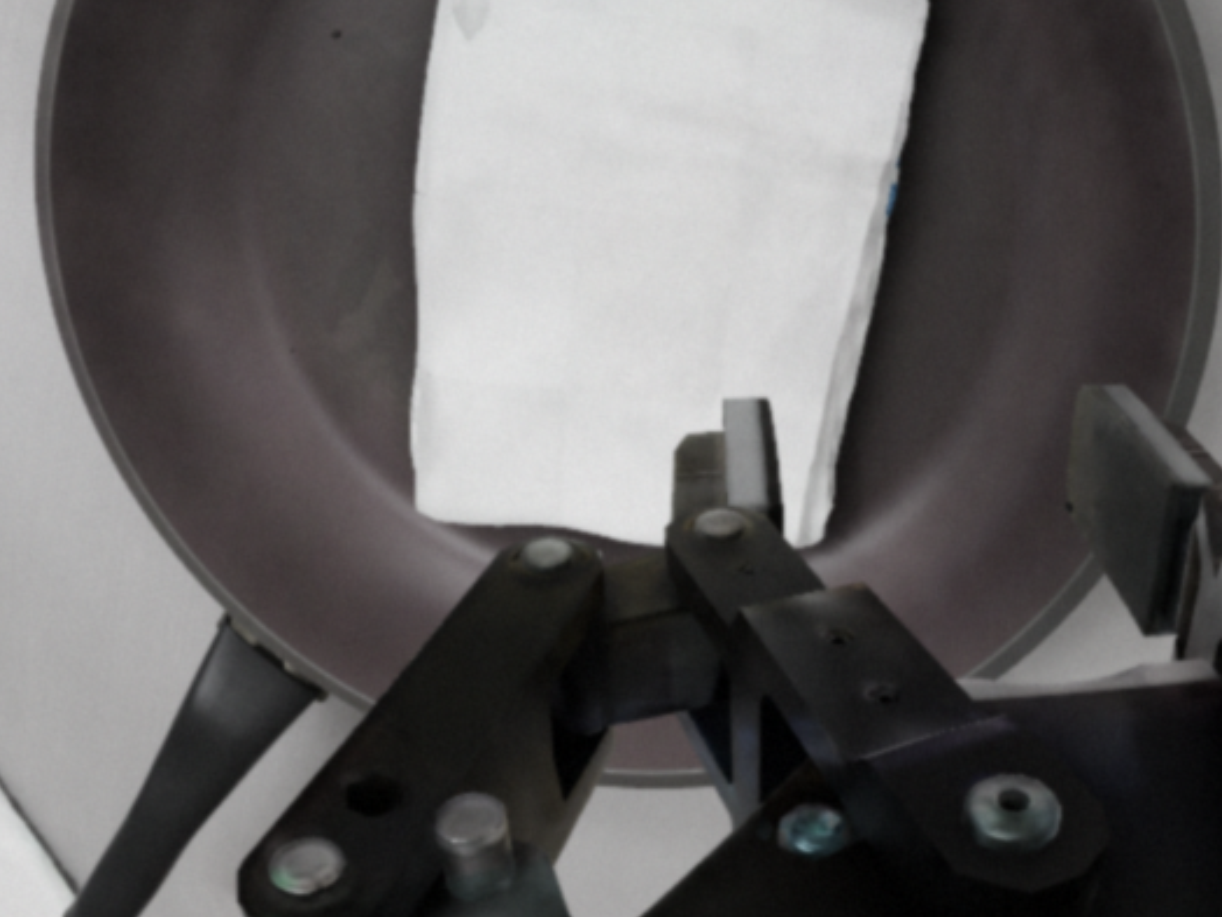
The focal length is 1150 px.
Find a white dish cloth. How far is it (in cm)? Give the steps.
Position in the image: (726, 106)
Endpoints: (417, 162), (889, 214)
Apparent size = √((889 - 417)² + (214 - 162)²) = 475 px
Actual size ≈ 12.2 cm
Depth = focal length · actual size / apparent size = 1150 · 12.2 / 475 = 29.5 cm
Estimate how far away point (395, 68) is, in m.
0.318
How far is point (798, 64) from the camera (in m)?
0.276
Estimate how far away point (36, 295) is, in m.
0.375
